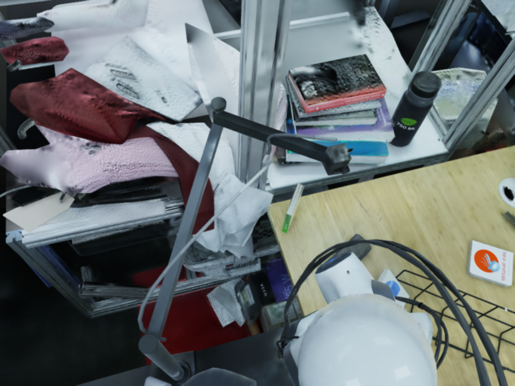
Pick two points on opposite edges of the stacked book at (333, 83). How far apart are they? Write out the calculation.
True size ≈ 23.9 cm
Endpoints: (295, 91), (378, 75)
Size in the image = √((378 − 295)² + (91 − 75)²) = 85 px
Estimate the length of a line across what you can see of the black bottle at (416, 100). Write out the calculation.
True size ≈ 23.8 cm
Endpoints: (391, 144), (433, 72)
Size in the image = √((433 − 391)² + (144 − 72)²) = 83 px
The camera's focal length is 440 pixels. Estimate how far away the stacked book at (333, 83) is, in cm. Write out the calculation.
Distance from the camera = focal length × true size / size in the image = 440 × 23.9 / 85 = 123.7 cm
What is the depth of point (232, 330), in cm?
168.8
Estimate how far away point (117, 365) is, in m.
1.610
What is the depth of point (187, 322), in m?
1.694
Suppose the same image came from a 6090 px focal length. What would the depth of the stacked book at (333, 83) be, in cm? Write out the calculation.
Distance from the camera = focal length × true size / size in the image = 6090 × 23.9 / 85 = 1712.4 cm
